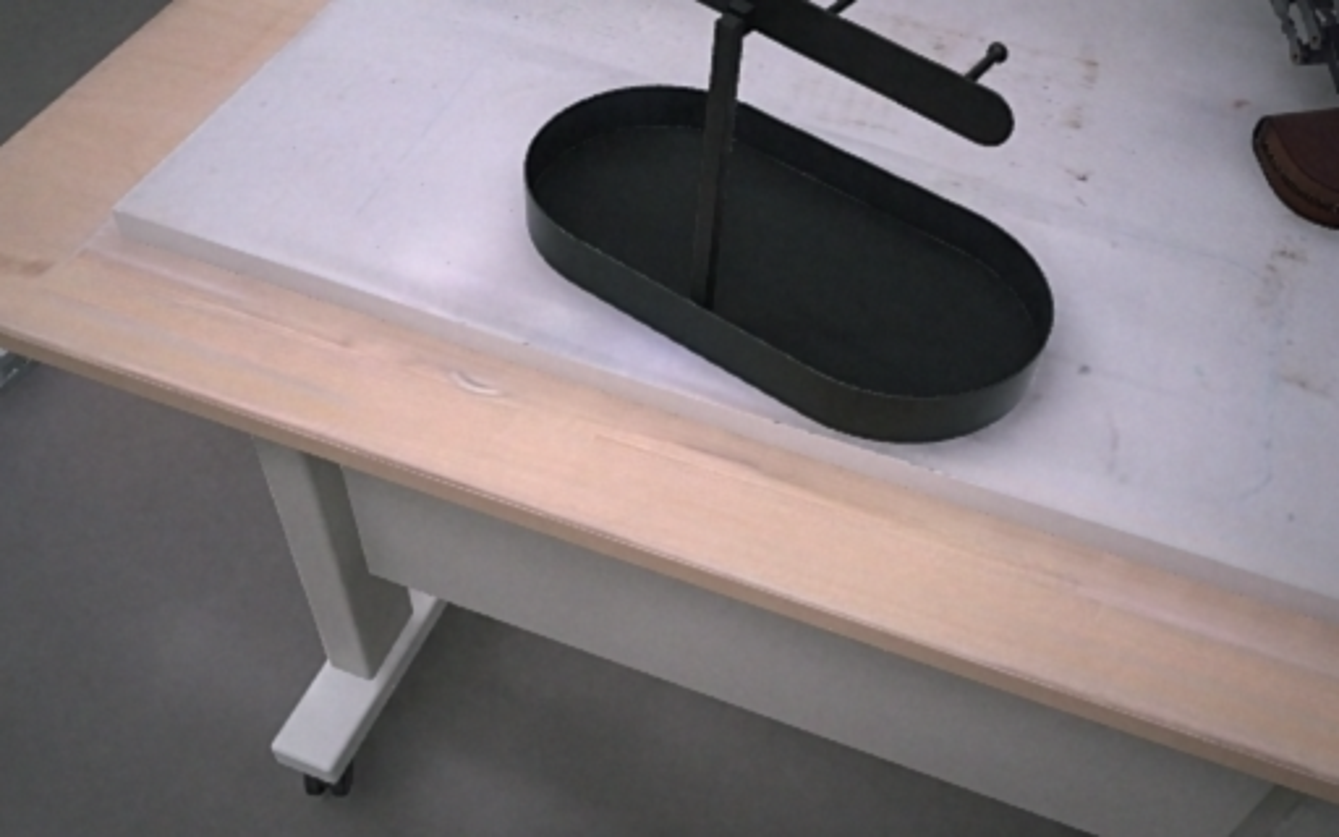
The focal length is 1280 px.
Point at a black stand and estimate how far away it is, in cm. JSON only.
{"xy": [791, 278], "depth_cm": 67.6}
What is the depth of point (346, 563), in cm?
100.2
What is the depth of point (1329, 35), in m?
0.747
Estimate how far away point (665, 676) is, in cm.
98.9
